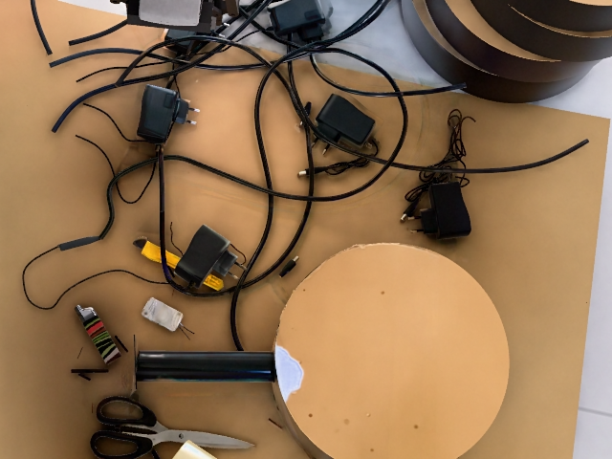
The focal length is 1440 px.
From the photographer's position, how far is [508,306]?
1977 mm

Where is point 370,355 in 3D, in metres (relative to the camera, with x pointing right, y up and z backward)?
(0.083, -0.162, -1.857)

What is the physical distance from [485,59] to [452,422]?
49.3cm

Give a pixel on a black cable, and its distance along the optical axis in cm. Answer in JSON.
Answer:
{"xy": [162, 209], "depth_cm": 193.6}

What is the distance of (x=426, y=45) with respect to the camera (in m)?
2.036

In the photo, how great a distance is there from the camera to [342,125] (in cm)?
199.7

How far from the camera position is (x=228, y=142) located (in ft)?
6.583

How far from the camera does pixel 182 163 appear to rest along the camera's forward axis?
1.991 meters

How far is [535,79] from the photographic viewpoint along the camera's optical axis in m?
1.977

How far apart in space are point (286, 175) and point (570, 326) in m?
0.442

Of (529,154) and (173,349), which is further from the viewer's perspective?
(529,154)

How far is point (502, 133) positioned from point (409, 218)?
195 millimetres

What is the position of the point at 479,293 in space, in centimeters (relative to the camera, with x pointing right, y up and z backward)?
(22.8, -8.3, -189.6)

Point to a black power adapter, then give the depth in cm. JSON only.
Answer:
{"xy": [332, 114], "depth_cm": 200.1}

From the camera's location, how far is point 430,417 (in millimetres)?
1842

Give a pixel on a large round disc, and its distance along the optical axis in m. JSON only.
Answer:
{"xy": [390, 330], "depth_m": 1.870}

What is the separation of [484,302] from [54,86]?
26.07 inches

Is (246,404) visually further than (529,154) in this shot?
No

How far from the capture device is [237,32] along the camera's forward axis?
2.030 metres

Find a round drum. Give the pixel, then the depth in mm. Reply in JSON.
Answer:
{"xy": [501, 52], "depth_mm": 1920}
